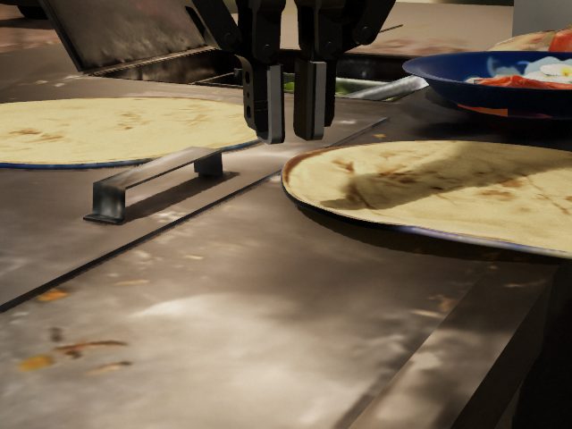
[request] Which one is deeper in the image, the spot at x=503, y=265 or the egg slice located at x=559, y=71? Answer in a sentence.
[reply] Of the pair the egg slice located at x=559, y=71 and the spot at x=503, y=265, the one farther out is the egg slice located at x=559, y=71.
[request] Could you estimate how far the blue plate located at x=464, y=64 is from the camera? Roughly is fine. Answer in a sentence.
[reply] The photo places the blue plate located at x=464, y=64 at a depth of 36 inches.
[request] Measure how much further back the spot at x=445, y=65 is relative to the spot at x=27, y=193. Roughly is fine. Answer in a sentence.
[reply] Subtracting the depth of the spot at x=27, y=193 from that of the spot at x=445, y=65 gives 14 inches.
